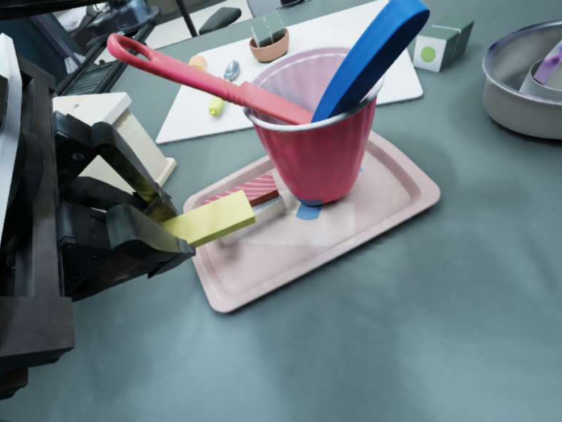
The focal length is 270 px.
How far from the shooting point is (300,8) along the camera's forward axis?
1.828ft

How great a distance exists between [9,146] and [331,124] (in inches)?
5.98

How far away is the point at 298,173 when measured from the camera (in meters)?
0.212

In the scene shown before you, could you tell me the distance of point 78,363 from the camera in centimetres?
22.6

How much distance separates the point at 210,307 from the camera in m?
0.233

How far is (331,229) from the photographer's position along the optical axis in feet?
0.818

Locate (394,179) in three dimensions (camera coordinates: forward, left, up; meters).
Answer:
(0.266, -0.104, 0.029)

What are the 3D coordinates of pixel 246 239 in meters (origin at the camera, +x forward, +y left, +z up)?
(0.262, 0.036, -0.028)

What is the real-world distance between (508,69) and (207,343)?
38.6cm

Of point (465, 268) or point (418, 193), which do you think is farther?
point (418, 193)

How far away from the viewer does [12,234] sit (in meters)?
0.074

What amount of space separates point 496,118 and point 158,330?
1.181 ft

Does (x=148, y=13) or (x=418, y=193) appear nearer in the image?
(x=418, y=193)

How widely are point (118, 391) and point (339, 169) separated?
0.254m

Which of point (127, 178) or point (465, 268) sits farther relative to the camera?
point (465, 268)

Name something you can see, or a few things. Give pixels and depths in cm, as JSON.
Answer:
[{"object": "red utensil", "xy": [167, 65], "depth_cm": 13.9}, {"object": "blue utensil", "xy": [400, 34], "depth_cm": 12.8}, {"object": "green sushi slice", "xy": [427, 58], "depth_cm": 34.0}, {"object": "red cup", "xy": [315, 167], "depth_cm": 20.3}, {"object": "yellow flat block", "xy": [200, 231], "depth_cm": 17.8}]

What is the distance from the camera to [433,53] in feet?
1.088

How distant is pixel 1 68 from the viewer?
92 millimetres
